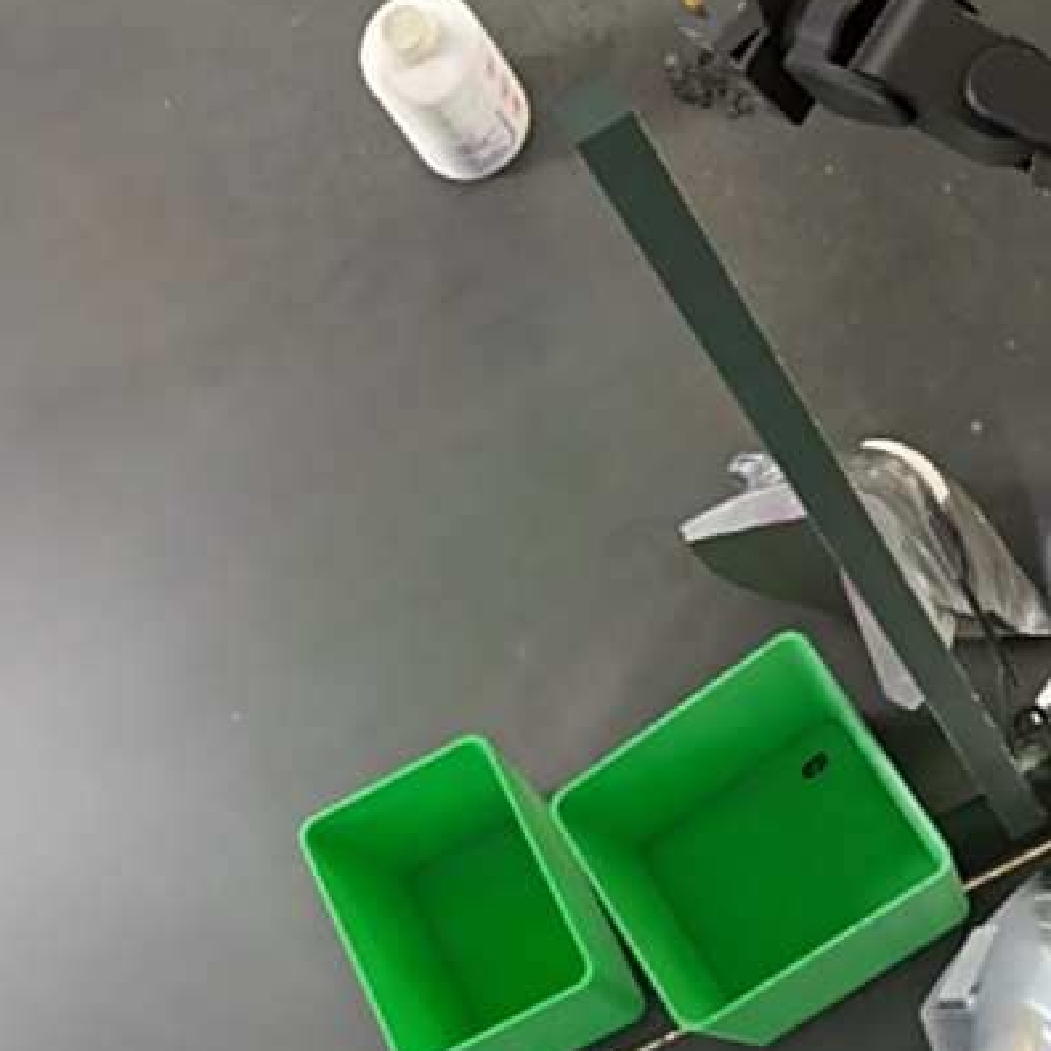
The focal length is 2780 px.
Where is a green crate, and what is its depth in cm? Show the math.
Location: (691, 818)
Endpoints: (626, 941), (891, 764)
Apparent size = √((891 − 626)² + (941 − 764)²) = 319 px
Real size ≈ 22.4 cm
Depth = focal length × real size / apparent size = 2780 × 22.4 / 319 = 195.2 cm
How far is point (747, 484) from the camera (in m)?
2.074
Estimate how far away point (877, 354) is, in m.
2.067
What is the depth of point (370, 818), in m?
1.955
